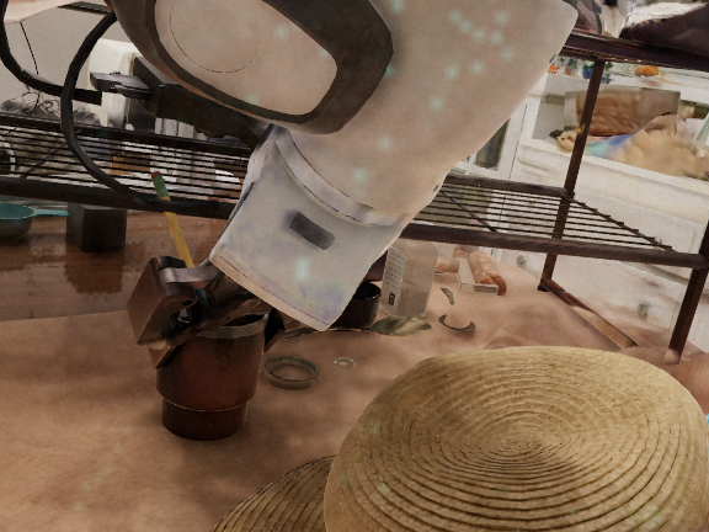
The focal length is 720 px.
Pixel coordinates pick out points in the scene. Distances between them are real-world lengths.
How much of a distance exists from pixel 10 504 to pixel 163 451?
0.097 metres

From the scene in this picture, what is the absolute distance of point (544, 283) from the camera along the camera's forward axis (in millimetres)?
949

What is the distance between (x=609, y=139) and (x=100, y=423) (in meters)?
1.917

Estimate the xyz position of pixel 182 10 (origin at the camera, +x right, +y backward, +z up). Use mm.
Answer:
(-61, -261, 92)

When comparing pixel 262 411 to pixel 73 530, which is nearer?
pixel 73 530

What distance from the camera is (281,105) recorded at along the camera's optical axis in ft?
0.932

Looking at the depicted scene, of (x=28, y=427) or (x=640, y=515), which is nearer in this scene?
(x=640, y=515)

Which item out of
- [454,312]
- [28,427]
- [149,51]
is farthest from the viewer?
[454,312]

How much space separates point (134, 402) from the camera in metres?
0.534

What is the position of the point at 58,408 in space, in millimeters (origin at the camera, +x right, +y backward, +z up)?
(-204, -507, -98)

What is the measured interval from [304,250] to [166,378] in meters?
0.207

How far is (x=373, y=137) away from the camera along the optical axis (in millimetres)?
309

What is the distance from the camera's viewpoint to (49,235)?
0.885 metres

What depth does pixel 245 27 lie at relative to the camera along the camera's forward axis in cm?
26.1

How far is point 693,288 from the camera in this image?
2.175 ft

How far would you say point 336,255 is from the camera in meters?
0.333

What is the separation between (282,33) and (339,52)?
0.070 ft
